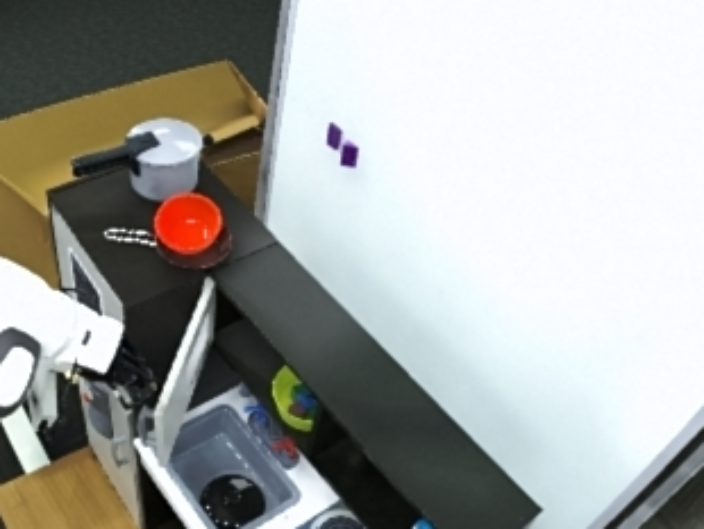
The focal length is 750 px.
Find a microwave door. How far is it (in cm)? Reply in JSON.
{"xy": [164, 414], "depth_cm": 100.1}
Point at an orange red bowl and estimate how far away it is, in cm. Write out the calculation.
Location: (176, 219)
Edge pixels: (160, 209), (215, 236)
Size in pixels = √((215 - 160)² + (236 - 209)²) = 61 px
Real size ≈ 9.8 cm
Distance = focal length · real size / size in pixels = 750 · 9.8 / 61 = 120.5 cm
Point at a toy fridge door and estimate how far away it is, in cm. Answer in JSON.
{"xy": [105, 407], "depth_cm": 141.0}
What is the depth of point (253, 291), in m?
1.151
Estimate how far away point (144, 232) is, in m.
1.163
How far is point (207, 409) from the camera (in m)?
1.424
